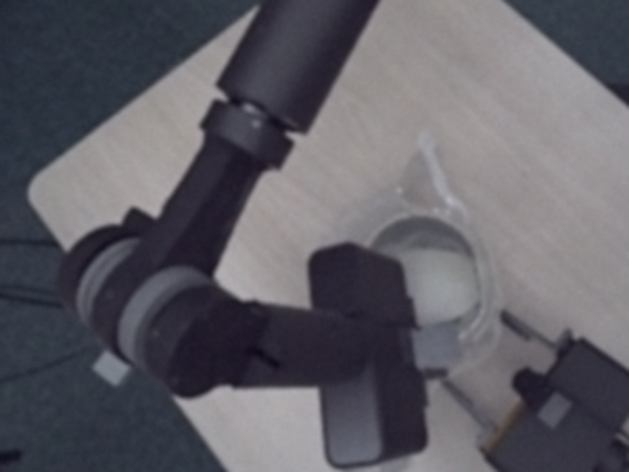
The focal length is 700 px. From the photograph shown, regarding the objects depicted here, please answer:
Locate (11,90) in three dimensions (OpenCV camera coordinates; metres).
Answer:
(-0.697, -0.342, 1.656)

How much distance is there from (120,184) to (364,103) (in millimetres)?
308

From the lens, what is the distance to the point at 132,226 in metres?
0.42

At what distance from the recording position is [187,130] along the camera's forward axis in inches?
34.11

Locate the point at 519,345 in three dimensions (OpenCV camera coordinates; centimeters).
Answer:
(21.9, 11.4, 75.3)

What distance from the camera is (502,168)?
0.80 m

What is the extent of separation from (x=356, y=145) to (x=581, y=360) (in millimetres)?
350

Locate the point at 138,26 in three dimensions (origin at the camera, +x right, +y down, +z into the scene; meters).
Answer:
(-0.415, -0.502, 1.658)

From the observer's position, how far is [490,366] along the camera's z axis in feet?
2.47

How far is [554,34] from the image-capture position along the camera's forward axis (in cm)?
151.6

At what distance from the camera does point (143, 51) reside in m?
1.64

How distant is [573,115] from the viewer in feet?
2.64

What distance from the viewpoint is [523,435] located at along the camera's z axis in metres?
0.63

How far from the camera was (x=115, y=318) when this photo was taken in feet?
1.21

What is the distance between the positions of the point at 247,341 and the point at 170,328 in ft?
0.17
